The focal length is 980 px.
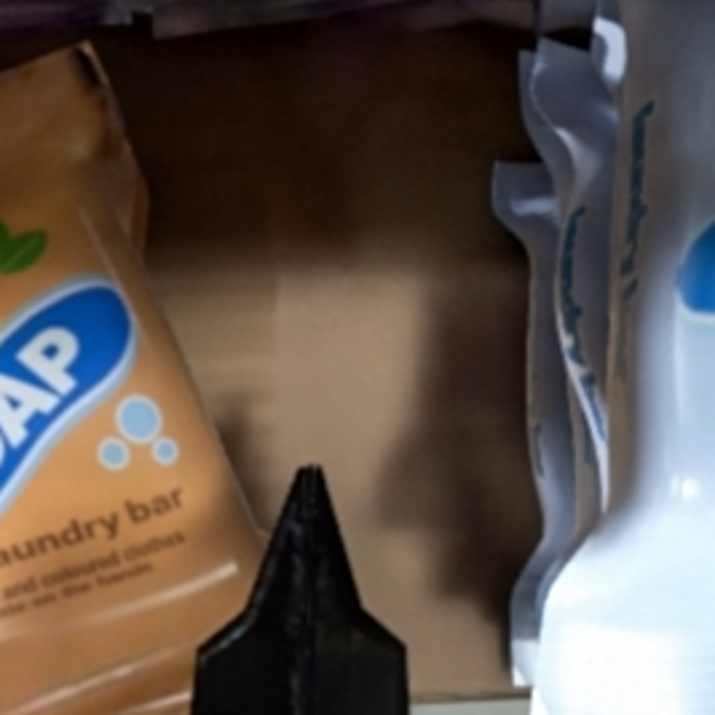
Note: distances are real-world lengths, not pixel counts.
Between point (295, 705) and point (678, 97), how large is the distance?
102 mm

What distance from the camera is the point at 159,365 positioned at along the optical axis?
0.182m

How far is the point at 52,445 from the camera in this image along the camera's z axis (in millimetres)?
179

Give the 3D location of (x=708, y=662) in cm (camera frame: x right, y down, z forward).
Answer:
(4.8, 4.2, 13.6)

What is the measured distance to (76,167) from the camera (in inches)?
7.60

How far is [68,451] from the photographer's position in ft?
0.586

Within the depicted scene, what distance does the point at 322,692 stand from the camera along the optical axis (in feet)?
0.351

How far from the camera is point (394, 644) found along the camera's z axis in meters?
0.111

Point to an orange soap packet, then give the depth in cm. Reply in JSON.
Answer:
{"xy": [17, 702], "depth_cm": 17.2}

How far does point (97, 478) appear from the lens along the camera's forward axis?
0.585 feet

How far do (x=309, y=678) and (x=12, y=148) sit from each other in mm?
138

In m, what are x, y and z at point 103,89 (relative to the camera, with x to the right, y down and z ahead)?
(-0.054, -0.056, 0.205)

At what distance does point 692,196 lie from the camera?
5.64 inches
